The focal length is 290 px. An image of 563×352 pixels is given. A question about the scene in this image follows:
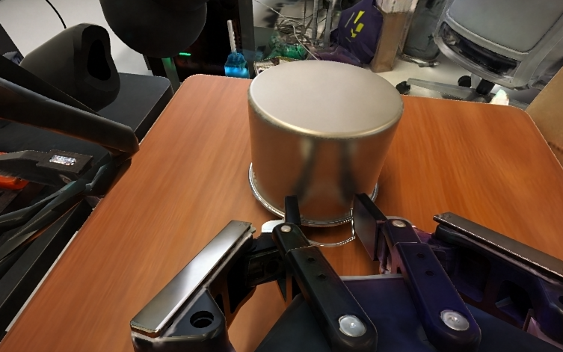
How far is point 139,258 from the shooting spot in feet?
0.58

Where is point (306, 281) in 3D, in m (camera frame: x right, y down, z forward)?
(0.007, 0.031, 0.086)

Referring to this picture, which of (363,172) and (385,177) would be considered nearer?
(363,172)

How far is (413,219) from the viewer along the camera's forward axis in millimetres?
199

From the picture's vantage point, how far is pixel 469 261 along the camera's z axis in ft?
0.39

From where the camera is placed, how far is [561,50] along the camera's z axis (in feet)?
3.53

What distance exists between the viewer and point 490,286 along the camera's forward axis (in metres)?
0.11

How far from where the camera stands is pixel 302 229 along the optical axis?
0.19m

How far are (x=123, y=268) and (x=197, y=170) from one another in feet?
0.28

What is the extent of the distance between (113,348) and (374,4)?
195.4cm

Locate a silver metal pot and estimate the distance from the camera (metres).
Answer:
(309,110), 0.151 metres

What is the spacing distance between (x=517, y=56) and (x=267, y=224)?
4.034 ft

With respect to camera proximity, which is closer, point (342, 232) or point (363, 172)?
point (363, 172)

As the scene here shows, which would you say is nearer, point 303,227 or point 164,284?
point 164,284

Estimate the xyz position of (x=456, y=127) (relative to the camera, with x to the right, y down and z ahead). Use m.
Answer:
(0.159, -0.044, 0.262)

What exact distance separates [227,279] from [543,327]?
103 millimetres

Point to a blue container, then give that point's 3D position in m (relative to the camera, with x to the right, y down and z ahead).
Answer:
(235, 66), at (-0.226, -0.540, 1.423)

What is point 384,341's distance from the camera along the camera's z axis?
0.240 ft

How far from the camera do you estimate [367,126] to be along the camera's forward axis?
14.2 centimetres
